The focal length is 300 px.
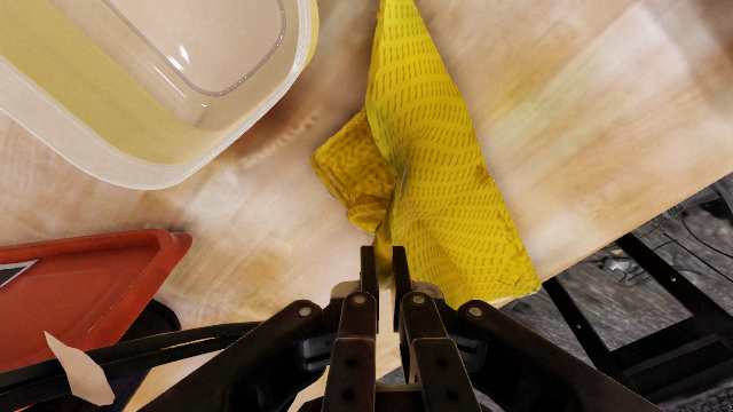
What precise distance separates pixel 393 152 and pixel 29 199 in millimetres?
257

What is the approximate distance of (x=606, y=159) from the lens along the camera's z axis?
0.600 ft

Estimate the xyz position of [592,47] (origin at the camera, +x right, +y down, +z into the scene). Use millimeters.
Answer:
(115, -81, 154)

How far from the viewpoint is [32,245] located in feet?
0.717

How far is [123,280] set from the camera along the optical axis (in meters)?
0.183

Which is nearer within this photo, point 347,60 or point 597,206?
point 347,60

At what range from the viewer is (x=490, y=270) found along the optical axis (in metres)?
0.206

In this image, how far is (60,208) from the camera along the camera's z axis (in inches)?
8.30

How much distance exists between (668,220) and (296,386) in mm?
1797

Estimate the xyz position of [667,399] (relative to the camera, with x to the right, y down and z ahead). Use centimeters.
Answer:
(68.4, 44.2, 68.7)

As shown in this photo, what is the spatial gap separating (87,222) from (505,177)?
290mm

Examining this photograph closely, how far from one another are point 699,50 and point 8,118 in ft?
1.259

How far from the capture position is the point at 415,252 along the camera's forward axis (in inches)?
7.09

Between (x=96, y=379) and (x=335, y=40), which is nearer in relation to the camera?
(x=96, y=379)

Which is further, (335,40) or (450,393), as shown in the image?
(335,40)

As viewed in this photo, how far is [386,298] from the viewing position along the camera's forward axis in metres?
0.246

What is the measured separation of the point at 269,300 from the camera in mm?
251

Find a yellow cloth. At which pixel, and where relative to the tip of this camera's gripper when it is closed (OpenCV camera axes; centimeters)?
(424, 121), offset (1.9, -6.9, -1.0)
